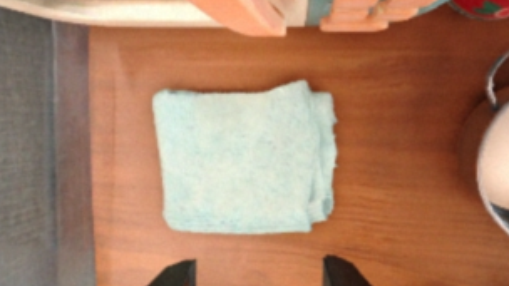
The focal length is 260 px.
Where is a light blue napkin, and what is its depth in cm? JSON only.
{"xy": [216, 148], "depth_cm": 17.7}
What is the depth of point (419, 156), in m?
0.17
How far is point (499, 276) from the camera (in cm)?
17.3
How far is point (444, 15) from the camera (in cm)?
16.4
